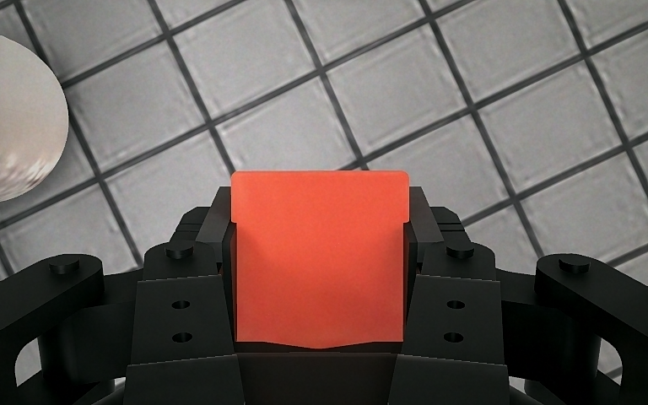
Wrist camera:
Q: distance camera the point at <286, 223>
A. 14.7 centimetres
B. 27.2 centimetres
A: A. 14.7 centimetres
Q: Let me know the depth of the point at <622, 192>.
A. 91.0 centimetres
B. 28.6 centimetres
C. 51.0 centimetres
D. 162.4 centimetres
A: B. 28.6 centimetres
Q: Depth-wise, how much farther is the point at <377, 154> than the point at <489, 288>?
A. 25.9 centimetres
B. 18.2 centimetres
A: B. 18.2 centimetres
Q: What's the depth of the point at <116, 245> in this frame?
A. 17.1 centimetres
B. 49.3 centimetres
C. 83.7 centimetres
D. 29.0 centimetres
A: D. 29.0 centimetres
